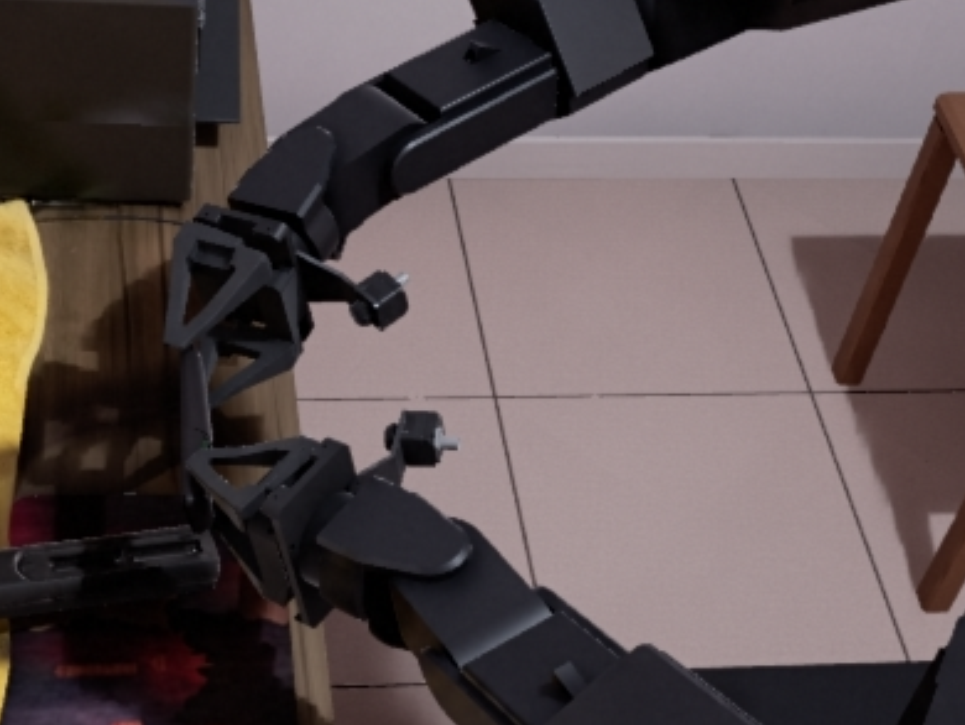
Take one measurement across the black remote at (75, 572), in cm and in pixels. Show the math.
Actual size: about 4.5 cm
Edge pixels: (71, 539), (80, 608)
Size in the image = sqrt((80 - 71)^2 + (608 - 539)^2) = 70 px
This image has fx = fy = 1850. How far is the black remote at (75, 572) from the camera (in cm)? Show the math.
Depth = focal length * actual size / size in the image = 1850 * 4.5 / 70 = 118.9 cm
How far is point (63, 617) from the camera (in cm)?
120.6
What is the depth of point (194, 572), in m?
1.211
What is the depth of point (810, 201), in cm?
271.0
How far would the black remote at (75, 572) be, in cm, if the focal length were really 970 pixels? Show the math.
Depth = focal length * actual size / size in the image = 970 * 4.5 / 70 = 62.4 cm
